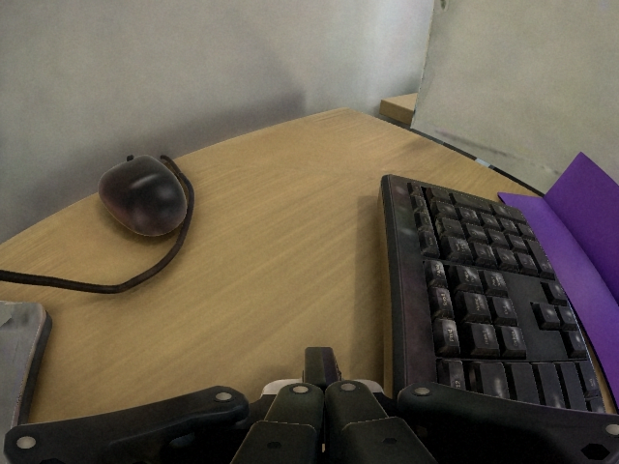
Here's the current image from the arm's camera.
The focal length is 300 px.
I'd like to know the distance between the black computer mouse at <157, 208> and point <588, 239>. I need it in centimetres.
Estimated: 36.7 cm.

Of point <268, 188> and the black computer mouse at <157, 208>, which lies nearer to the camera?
I'd say the black computer mouse at <157, 208>.

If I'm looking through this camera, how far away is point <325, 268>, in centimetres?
Looks like 18.5 cm.

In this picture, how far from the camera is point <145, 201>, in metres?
Maybe 0.178 m.

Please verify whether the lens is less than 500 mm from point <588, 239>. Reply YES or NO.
YES.

